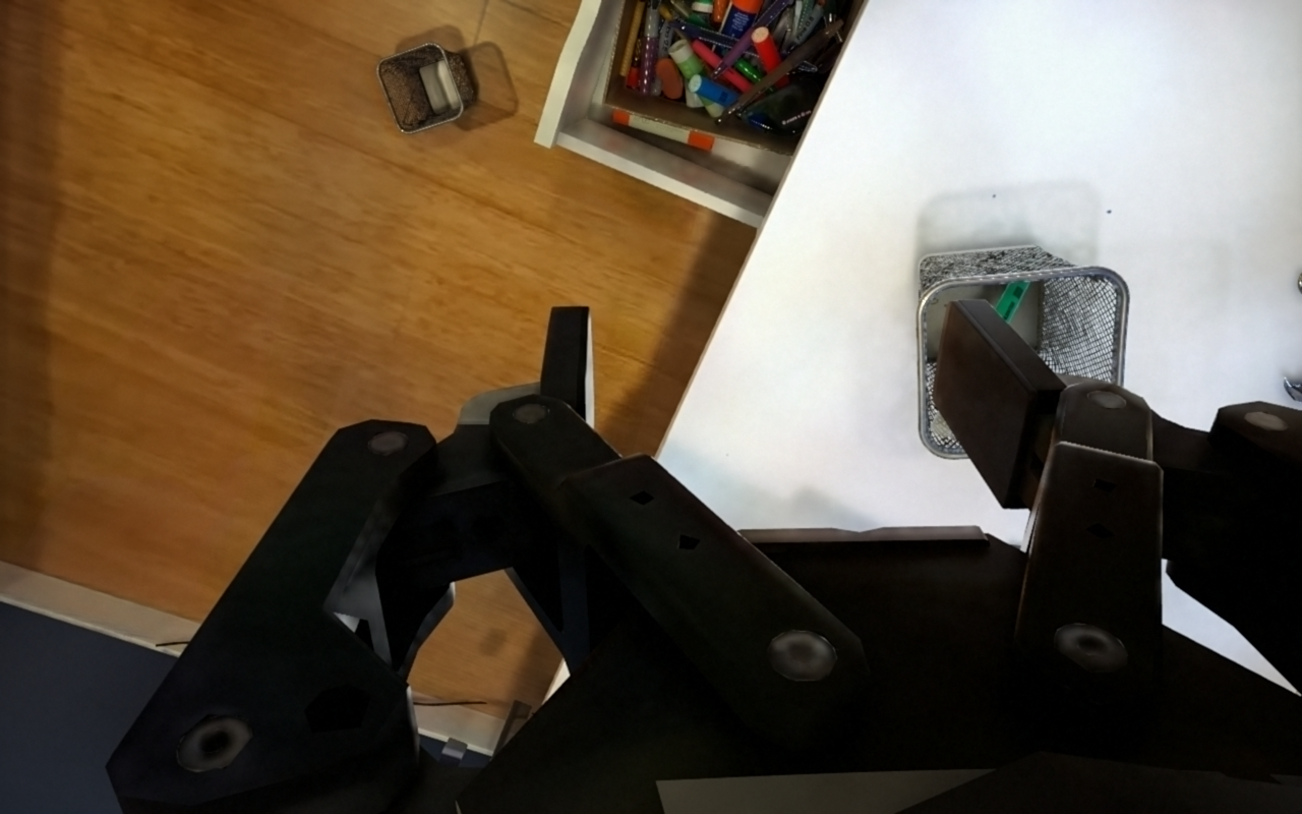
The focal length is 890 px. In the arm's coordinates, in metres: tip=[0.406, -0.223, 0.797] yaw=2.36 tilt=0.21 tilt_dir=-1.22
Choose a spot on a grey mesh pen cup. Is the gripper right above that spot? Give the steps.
Grey mesh pen cup: at (986, 277)
Spot straight below the gripper: (791, 74)
Gap right in the image: about 0.101 m
Gap up in the image: about -0.062 m
Image right, in the arm's axes = (cos(yaw), sin(yaw)) = (cos(2.36), sin(2.36)) = (-0.710, 0.704)
Image up, in the arm's axes = (-sin(yaw), cos(yaw)) = (-0.704, -0.710)
Move = gap right * image right + gap up * image up = 0.101 * (-0.710, 0.704) + (-0.062) * (-0.704, -0.710) = (-0.028, 0.115) m
Goal = tip + move = (0.406, -0.223) + (-0.028, 0.115) = (0.378, -0.108) m
Length of the move = sqrt((-0.028)^2 + 0.115^2) = 0.118 m
Lined up (within 0.02 m)? 0.118 >= 0.02, so no
